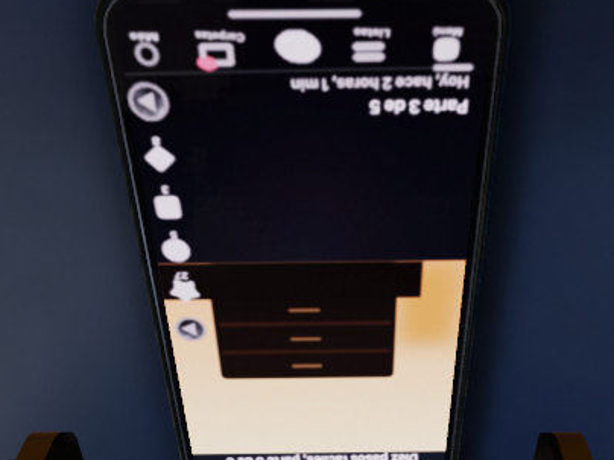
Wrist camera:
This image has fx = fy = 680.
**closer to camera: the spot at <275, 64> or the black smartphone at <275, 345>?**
the spot at <275, 64>

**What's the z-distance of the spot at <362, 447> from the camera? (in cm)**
18 centimetres

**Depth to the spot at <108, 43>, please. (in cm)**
13 centimetres

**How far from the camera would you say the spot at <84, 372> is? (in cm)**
19 centimetres

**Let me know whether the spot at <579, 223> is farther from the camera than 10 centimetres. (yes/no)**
yes

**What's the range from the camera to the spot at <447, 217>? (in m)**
0.14 metres

